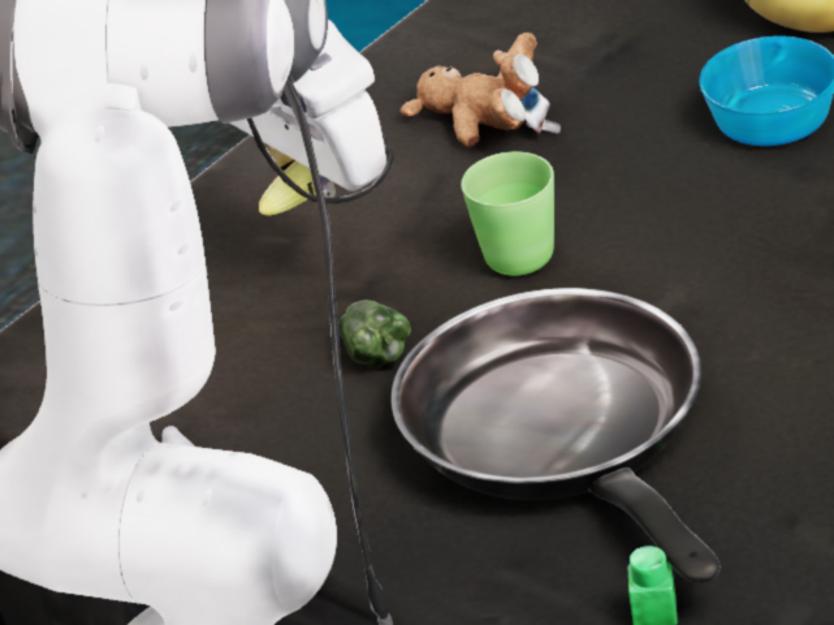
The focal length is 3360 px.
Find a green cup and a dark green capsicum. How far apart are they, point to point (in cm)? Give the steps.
Green cup: pixel (521, 220), depth ≈ 271.9 cm
Dark green capsicum: pixel (380, 336), depth ≈ 269.1 cm
Offset across the image ≈ 14.9 cm
Depth offset = 271.9 - 269.1 = 2.8 cm
Distance = √(offset across the image² + depth offset²) = √(14.9² + 2.8²) = 15.2 cm
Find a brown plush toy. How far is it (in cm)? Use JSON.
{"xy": [474, 98], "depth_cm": 292.6}
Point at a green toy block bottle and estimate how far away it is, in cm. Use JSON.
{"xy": [655, 573], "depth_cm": 238.1}
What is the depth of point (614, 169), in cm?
286.2
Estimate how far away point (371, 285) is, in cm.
279.8
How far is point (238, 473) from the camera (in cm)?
222.7
